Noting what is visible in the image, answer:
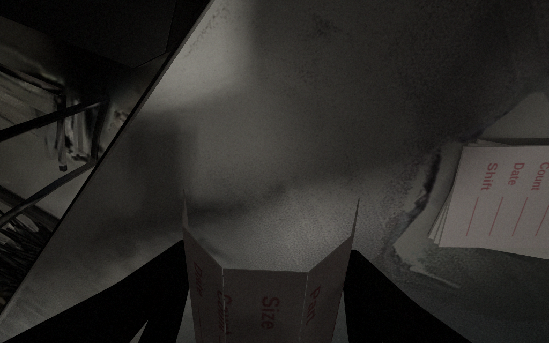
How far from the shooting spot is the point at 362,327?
0.294 feet

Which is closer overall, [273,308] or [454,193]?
[273,308]

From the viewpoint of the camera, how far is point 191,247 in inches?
3.02

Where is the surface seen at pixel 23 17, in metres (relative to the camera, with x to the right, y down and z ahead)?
(-0.534, -0.327, 0.659)

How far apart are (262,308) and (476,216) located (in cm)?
13.5

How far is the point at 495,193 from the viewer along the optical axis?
149mm

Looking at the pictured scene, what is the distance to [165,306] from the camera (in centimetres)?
9.2

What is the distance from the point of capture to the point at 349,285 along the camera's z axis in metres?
0.099

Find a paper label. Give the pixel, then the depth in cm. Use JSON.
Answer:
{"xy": [259, 312], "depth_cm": 7.2}

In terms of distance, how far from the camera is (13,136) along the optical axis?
68.4cm

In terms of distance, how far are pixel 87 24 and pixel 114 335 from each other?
78.1cm

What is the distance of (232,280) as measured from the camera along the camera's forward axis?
0.067m

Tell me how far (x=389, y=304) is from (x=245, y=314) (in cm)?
3.3

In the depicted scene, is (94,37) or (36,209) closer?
(94,37)

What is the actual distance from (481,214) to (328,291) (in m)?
0.118

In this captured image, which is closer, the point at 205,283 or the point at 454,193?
the point at 205,283

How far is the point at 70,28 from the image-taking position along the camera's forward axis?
0.663 meters

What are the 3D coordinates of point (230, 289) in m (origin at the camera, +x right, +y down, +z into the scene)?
(-0.010, 0.026, 0.068)
